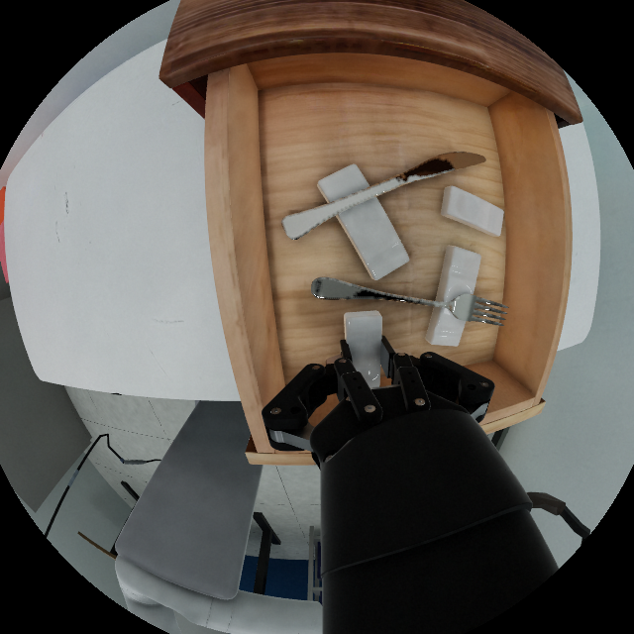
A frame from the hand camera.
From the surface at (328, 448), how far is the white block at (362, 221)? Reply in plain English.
Roughly 16.9 cm.
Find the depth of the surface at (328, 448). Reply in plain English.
9.3 cm.
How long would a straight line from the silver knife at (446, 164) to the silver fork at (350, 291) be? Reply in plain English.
Around 15.7 cm.
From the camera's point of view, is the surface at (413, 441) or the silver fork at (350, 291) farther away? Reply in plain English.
That would be the silver fork at (350, 291).
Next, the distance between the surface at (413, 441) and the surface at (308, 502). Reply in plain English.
Roughly 156.1 cm in a straight line.
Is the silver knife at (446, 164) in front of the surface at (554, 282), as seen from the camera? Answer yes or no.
No.
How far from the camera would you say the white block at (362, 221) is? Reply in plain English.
That's 18.7 cm.
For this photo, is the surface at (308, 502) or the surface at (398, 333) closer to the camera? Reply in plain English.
Looks like the surface at (398, 333).
